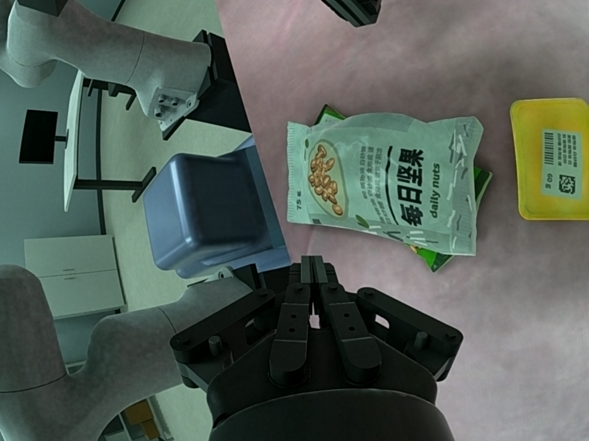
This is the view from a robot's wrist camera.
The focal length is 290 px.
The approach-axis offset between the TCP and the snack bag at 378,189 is 5.3 cm.
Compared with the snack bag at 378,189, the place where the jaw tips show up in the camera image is lower.
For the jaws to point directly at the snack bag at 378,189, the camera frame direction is up.
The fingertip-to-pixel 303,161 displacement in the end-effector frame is 0.2 cm left, 5.4 cm up and 13.4 cm forward.
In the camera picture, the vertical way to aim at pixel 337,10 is up.
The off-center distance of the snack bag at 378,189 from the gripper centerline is 5.5 cm right.
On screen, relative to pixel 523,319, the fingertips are higher.
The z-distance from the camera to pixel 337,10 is 13.7 cm.
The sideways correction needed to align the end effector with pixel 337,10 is 1.4 cm right.
